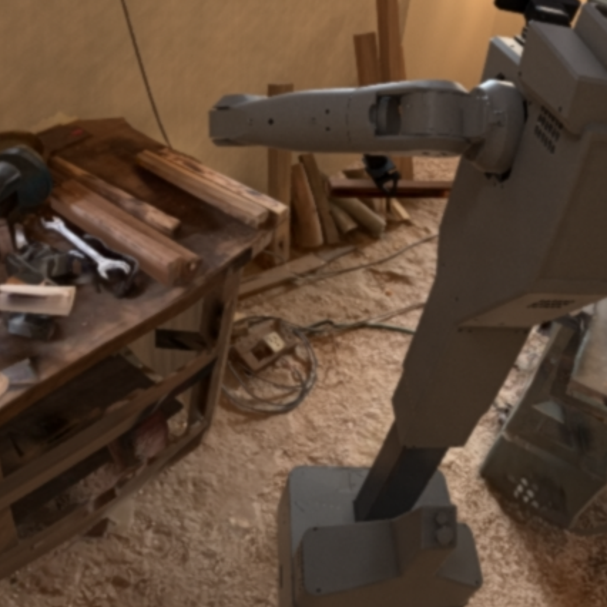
**Of the point at <422, 148> and the point at <563, 76>, which one is farther from the camera?**
point at <422, 148>

**I'd like to know how much farther the point at <281, 89> is than the point at <483, 339> from where the camera is. (Unit: m) Just the number.**
1.50

**What's the camera's distance to the point at <66, 161>? (Unit: m) Just the number.**
1.67

**What's the camera's distance to the point at <170, 221>? (Unit: m) Just the number.**
1.57

**What's the camera's distance to the point at <426, 439>? (Unit: m) Just the number.**
1.46

